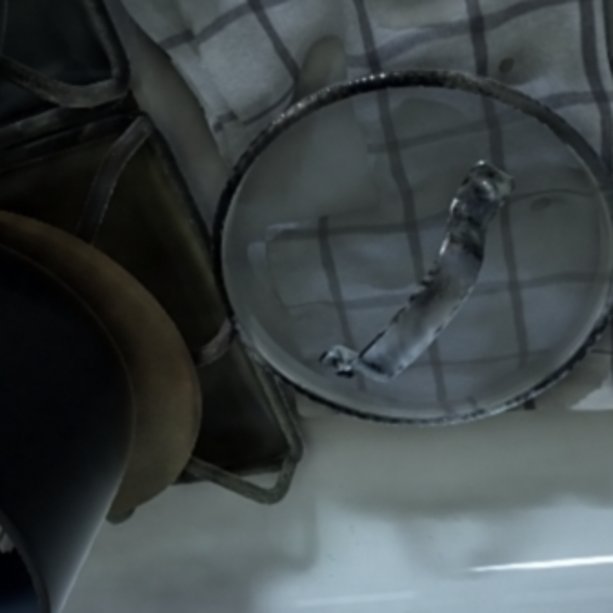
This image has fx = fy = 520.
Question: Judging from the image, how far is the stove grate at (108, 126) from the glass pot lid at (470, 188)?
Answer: 0.153 m

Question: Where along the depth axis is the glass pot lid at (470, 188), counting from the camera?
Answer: 0.186 m

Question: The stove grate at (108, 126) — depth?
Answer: 0.216 m

